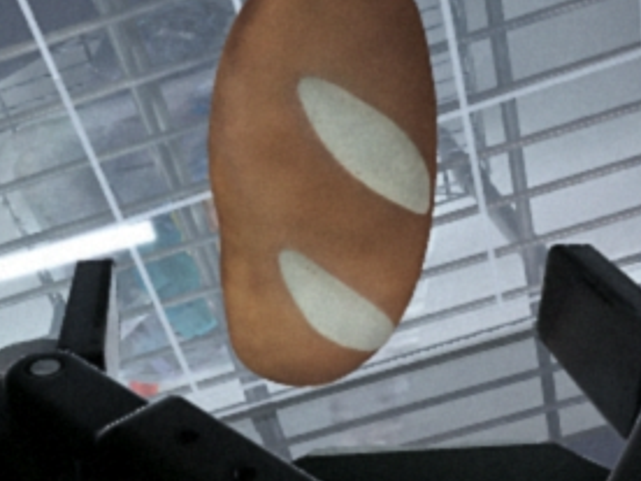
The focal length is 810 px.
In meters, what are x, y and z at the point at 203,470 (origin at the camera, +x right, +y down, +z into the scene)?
(-0.013, 0.025, 0.086)

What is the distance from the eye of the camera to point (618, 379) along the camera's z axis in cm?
14.3

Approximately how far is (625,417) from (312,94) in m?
0.106

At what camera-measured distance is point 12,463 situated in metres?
0.106

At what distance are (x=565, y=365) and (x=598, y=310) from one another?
0.058ft

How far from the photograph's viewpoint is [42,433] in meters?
0.103

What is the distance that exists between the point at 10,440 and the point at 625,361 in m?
0.099

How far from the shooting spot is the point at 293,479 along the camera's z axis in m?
0.086

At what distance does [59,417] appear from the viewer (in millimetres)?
100

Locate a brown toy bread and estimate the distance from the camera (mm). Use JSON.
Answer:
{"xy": [365, 182], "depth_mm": 213}

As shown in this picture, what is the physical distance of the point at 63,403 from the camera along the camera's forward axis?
0.336 ft

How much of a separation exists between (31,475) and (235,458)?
38mm

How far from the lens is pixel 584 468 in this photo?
10.1 cm

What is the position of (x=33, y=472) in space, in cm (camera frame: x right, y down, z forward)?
(-4.0, 3.2, 10.8)

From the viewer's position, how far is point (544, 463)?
0.102 meters
